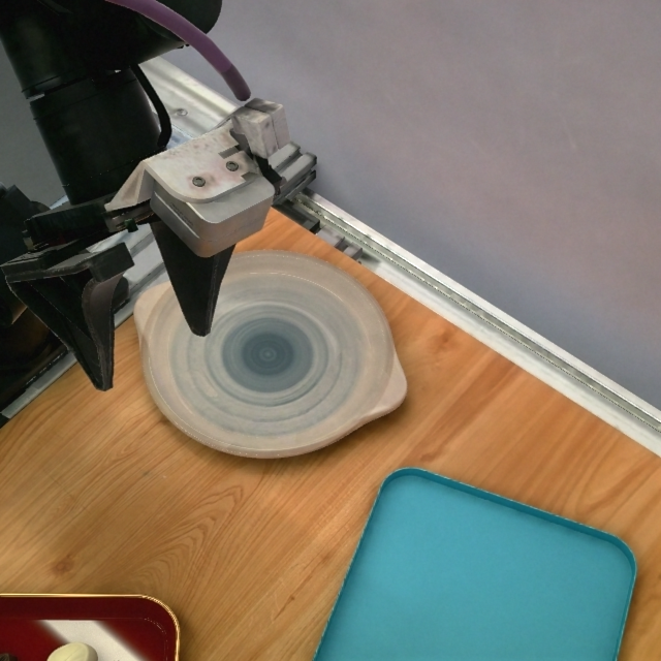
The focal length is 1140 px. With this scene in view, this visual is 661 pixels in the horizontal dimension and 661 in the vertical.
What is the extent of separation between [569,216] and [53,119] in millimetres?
433

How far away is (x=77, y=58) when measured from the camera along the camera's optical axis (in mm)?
548

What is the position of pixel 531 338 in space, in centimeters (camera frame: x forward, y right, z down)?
(96.6, 17.0, 0.7)

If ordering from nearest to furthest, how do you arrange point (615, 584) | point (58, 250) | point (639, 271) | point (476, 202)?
point (58, 250) → point (615, 584) → point (639, 271) → point (476, 202)

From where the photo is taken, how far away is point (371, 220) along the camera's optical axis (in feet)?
3.372

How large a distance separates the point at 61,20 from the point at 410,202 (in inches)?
19.37

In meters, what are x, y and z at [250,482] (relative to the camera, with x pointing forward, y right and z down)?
(0.825, -0.058, 0.110)

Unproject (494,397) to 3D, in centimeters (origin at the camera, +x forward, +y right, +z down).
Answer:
(87.7, 12.6, 5.1)

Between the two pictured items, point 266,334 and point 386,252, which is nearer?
point 266,334

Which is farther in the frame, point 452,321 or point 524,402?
point 452,321

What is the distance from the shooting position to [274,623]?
76.4 centimetres

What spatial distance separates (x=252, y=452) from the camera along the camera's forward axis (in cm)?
81.8

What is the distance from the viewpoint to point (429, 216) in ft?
3.175

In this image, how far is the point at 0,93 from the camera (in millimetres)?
1044

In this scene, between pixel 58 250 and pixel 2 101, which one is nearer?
pixel 58 250

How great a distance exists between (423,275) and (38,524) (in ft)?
1.316

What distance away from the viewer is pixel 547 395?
88.0 centimetres

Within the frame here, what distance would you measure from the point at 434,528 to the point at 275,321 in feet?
0.689

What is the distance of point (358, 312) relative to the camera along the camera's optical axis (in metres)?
0.902

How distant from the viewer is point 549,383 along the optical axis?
0.939 meters

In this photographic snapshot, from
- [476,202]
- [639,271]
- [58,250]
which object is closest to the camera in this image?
[58,250]

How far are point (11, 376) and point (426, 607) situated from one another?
348 millimetres

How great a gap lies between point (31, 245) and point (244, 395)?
0.293m
